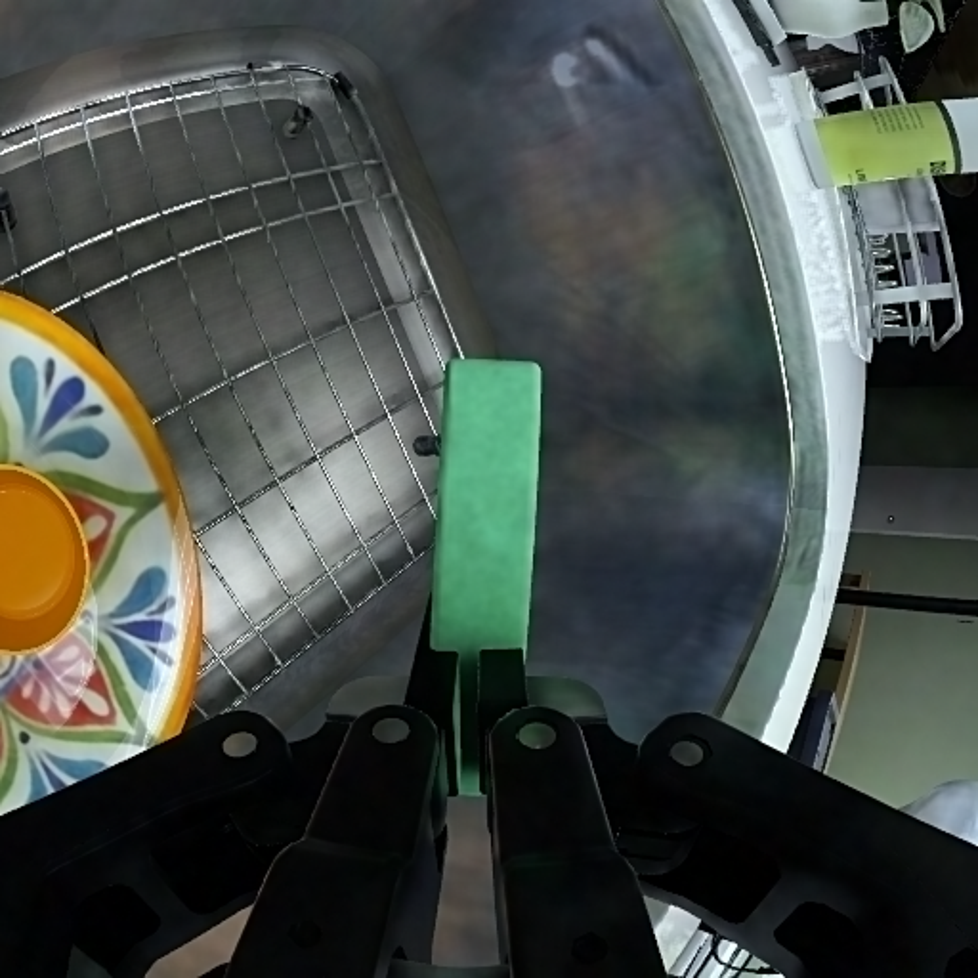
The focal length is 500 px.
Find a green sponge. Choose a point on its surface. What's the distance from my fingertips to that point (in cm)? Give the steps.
Where the fingertips would meet: pixel (473, 630), depth ≈ 10.3 cm
Green sponge: pixel (486, 533), depth ≈ 7.8 cm
Forward = object depth − fingertip depth = 7.8 − 10.3 = -2.5 cm
Right of the fingertips ≈ 0.3 cm
Down from the fingertips ≈ -2.3 cm
Total distance = √(forward² + right² + down²) = √((-2.5)² + 0.3² + (-2.3)²) = 3.4 cm
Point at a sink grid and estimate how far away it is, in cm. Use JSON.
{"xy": [295, 127], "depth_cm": 23.7}
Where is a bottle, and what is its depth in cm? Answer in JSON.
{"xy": [914, 132], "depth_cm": 20.0}
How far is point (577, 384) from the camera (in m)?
0.311
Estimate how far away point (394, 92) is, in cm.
25.8
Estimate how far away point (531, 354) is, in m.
0.319
